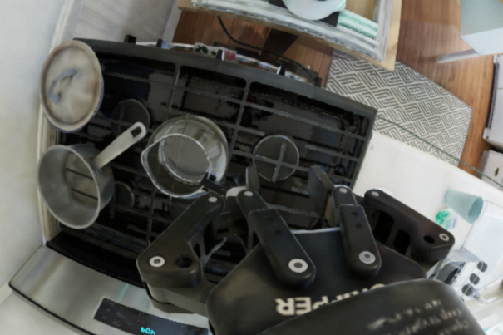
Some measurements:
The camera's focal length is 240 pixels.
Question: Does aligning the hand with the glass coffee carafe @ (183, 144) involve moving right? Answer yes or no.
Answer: no

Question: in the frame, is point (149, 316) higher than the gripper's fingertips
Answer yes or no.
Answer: no

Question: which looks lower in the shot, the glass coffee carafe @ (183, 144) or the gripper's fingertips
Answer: the gripper's fingertips

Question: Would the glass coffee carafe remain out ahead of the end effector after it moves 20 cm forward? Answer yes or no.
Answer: yes

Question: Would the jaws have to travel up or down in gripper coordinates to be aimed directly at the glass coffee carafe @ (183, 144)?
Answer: down

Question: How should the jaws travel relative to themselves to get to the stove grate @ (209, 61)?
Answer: 9.1 cm left, 10.0 cm up, 33.6 cm forward

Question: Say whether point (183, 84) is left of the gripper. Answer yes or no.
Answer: yes

